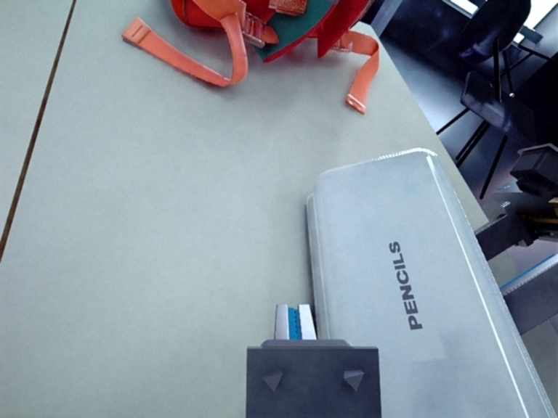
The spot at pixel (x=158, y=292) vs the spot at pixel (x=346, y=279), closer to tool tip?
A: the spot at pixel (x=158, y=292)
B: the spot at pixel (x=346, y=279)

B

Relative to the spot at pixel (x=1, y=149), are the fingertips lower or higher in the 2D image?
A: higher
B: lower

B

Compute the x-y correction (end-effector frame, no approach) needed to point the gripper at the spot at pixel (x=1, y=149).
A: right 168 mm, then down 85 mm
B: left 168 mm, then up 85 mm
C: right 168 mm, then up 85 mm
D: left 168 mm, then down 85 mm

B

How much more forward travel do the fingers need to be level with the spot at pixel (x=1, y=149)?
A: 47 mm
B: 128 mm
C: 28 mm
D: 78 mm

A

